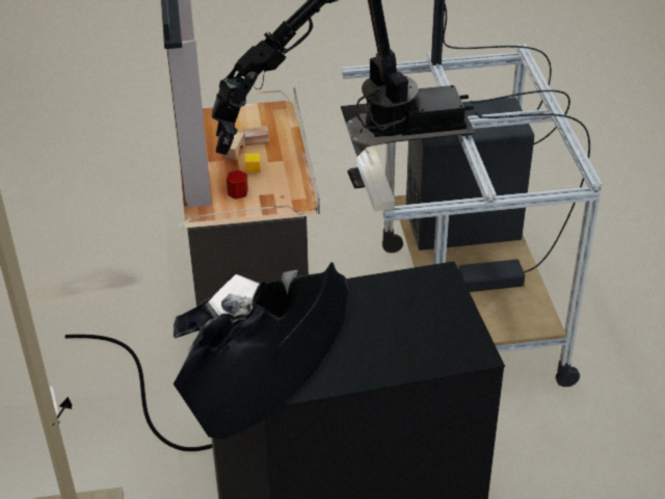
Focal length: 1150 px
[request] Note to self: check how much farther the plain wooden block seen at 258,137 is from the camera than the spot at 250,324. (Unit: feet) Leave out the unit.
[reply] 1.4
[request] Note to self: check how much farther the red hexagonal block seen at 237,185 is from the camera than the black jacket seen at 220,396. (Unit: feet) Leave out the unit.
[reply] 1.2
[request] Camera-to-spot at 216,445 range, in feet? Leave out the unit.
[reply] 6.8
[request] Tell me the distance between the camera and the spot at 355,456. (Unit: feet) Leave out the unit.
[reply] 6.5
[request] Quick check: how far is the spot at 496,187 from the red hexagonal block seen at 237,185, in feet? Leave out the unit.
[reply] 2.2
